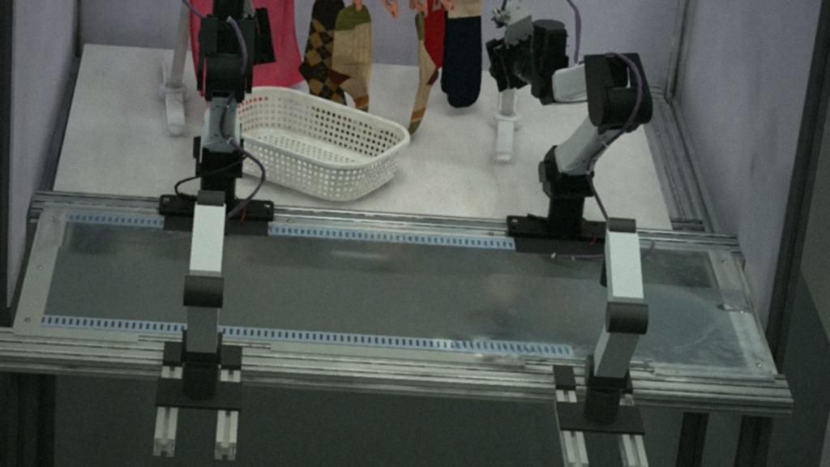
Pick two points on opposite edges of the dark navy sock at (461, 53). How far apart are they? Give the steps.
True span ≈ 6.8 cm
Opposite edges: (448, 53), (482, 53)
Span in the image = 482 − 448 = 34 px
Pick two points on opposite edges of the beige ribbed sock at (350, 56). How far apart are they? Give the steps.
True span ≈ 7.5 cm
Opposite edges: (332, 56), (371, 58)
Span in the image = √((371 − 332)² + (58 − 56)²) = 39 px
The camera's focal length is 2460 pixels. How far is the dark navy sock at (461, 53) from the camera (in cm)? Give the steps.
Depth = focal length × true span / span in the image = 2460 × 6.8 / 34 = 492.0 cm
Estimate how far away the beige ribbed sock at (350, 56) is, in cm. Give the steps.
Depth = focal length × true span / span in the image = 2460 × 7.5 / 39 = 473.1 cm
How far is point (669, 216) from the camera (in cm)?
456.8
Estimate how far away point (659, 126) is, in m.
4.89
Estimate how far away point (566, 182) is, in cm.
429.1
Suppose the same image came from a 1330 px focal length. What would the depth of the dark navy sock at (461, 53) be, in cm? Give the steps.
Depth = focal length × true span / span in the image = 1330 × 6.8 / 34 = 266.0 cm
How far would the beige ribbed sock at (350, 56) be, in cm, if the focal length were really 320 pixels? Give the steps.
Depth = focal length × true span / span in the image = 320 × 7.5 / 39 = 61.5 cm
